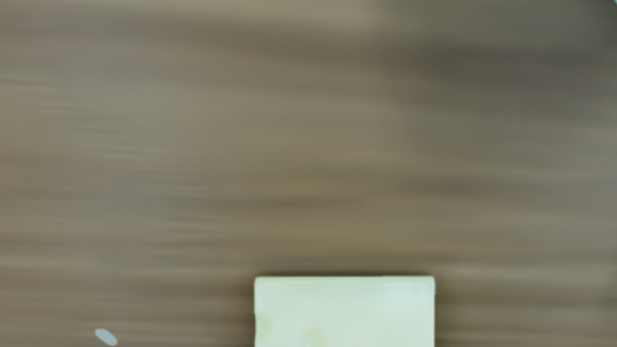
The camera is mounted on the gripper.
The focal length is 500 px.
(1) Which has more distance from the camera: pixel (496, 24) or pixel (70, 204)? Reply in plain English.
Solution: Pixel (70, 204), by depth.
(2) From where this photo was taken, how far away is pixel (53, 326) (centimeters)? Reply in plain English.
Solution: Its depth is about 11.3 cm.
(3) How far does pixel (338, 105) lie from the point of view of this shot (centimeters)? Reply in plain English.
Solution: That's 8.2 cm.
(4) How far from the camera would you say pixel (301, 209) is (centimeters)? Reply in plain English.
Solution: Approximately 9.3 cm.
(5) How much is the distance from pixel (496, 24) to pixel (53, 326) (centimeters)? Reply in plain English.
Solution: approx 10.8 cm
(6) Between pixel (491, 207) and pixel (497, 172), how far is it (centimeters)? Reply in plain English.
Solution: Best guess: 0.8 cm.
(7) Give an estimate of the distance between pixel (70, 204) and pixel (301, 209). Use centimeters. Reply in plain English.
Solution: They're about 4.2 cm apart.
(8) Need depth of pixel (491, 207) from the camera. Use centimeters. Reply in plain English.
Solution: I'd estimate 9.0 cm.
